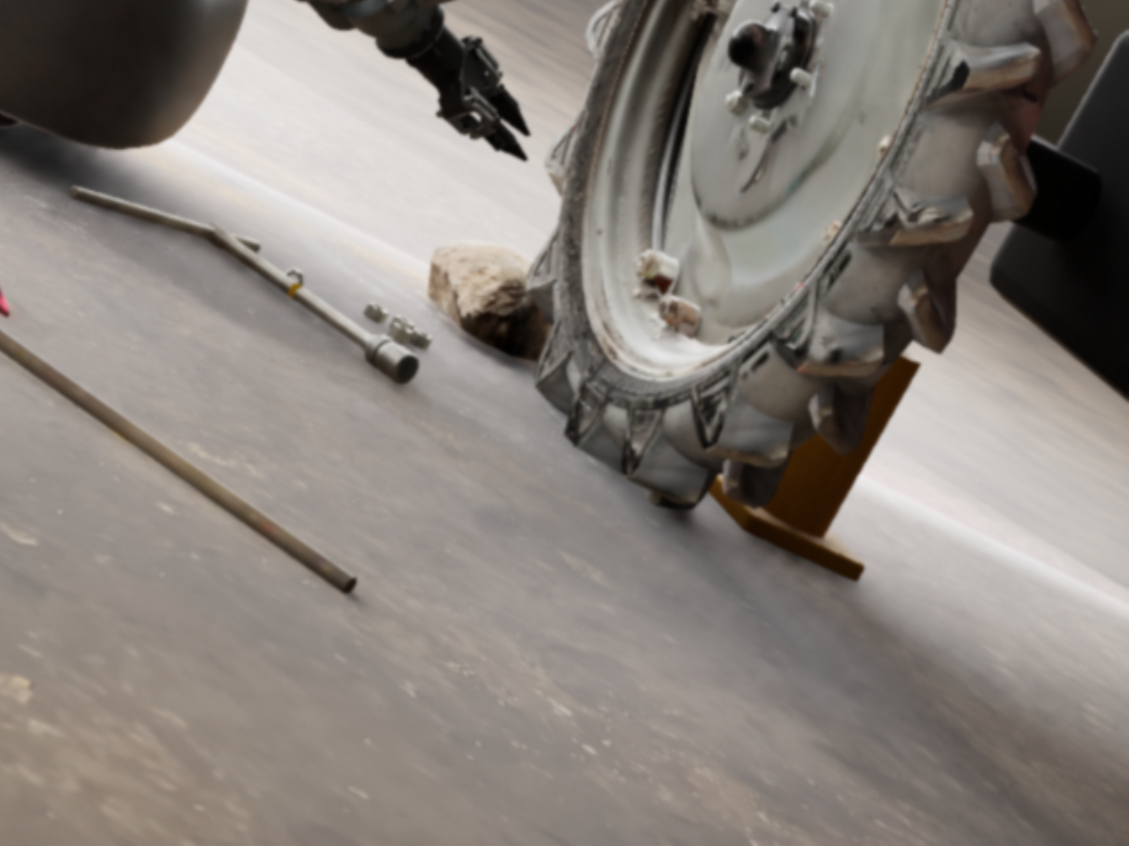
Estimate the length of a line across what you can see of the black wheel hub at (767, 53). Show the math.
Real span ≈ 10.2 cm
Edges: (744, 96), (794, 6)
Span in the image = √((794 - 744)² + (96 - 6)²) = 103 px
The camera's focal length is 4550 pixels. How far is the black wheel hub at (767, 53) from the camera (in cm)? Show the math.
Depth = focal length × real span / span in the image = 4550 × 10.2 / 103 = 450.6 cm
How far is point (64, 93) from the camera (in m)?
4.21
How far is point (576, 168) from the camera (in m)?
4.64
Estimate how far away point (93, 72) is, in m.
4.22
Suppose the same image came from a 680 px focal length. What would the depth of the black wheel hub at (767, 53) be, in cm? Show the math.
Depth = focal length × real span / span in the image = 680 × 10.2 / 103 = 67.3 cm
